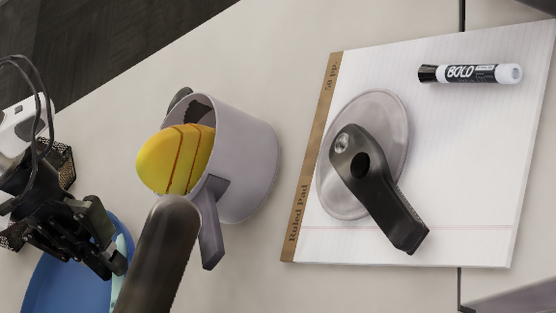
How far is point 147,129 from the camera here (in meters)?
1.768

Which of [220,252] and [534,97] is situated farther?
[220,252]

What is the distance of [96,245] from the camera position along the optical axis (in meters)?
1.643

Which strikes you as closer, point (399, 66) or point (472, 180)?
point (472, 180)

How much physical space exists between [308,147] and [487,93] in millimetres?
242

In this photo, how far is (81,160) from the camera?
1876 mm

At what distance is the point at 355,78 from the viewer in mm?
1458

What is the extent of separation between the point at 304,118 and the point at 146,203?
281 millimetres

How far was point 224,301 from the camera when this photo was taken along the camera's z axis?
1527 mm

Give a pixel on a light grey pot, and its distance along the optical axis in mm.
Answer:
(250, 174), 1501 mm

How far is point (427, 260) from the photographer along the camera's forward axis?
4.237 feet

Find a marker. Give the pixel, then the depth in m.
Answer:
(470, 73), 1.299 m

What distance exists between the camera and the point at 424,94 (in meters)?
1.367

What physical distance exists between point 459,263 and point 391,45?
263mm

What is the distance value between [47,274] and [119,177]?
0.158 m

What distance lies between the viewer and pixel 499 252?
122.5 cm

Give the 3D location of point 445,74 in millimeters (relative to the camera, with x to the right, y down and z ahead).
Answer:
(148, -72, 1326)

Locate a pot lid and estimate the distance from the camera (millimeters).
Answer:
(371, 186), 1344 millimeters

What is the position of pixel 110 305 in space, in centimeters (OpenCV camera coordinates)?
(-18.7, 16.7, 167.9)
